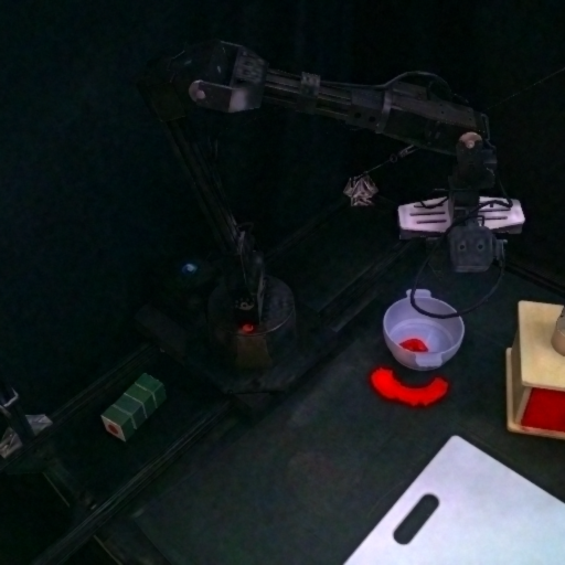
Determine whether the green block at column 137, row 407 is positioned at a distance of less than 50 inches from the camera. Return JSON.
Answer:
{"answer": true}
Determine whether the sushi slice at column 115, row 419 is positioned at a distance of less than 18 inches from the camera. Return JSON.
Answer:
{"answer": false}
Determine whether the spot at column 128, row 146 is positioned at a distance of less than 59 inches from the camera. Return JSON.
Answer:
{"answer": true}
